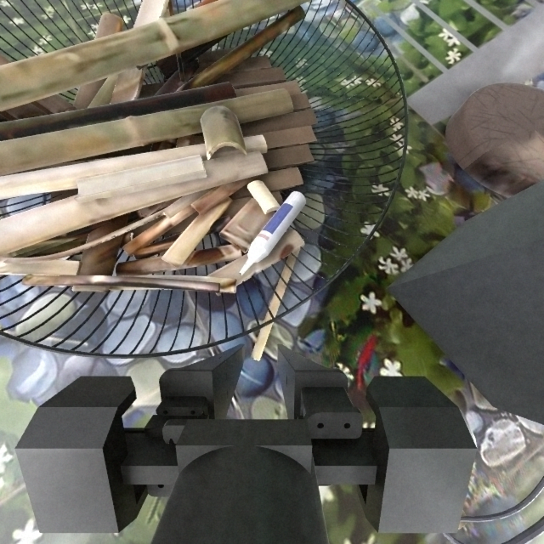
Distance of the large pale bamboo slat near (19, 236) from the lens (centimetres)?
Roughly 15.6 centimetres
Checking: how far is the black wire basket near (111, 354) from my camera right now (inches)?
Roughly 5.0 inches
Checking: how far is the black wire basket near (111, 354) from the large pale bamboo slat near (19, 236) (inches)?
Roughly 5.2 inches
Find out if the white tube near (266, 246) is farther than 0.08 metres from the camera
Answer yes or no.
Yes
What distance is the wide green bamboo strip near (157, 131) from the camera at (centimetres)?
Roughly 19.6 centimetres
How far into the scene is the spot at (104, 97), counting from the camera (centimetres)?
Roughly 21.7 centimetres
